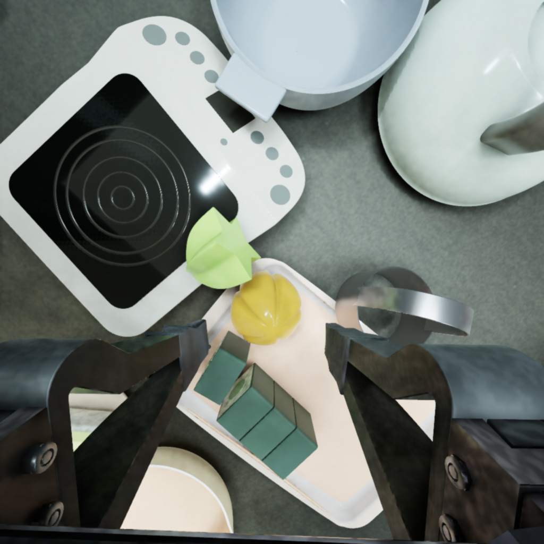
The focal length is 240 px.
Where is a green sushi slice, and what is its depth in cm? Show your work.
Location: (246, 402)
Edge pixels: (222, 426), (271, 377)
Size in the image = sqrt((271 - 222)^2 + (426 - 377)^2) = 69 px
Real size ≈ 4.9 cm
Depth = focal length * real size / size in the image = 240 * 4.9 / 69 = 17.0 cm
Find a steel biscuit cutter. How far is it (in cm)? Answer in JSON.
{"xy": [423, 313], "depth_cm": 12.1}
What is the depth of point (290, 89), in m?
0.137
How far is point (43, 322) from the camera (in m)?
0.203
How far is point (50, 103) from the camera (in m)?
0.154
